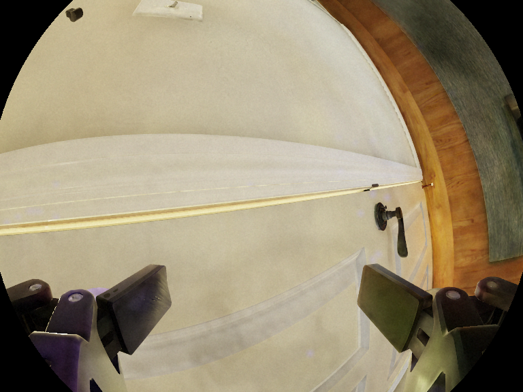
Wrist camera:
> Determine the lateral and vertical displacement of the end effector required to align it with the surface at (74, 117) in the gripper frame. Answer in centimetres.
18.6cm left, 12.0cm up
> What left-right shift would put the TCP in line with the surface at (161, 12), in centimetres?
16.7cm left
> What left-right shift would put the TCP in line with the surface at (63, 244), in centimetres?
16.7cm left
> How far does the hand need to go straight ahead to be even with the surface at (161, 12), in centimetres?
7.8cm
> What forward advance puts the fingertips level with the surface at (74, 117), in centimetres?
2.0cm
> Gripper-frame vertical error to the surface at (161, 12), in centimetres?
34.9cm up
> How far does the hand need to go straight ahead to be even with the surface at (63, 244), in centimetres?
0.7cm
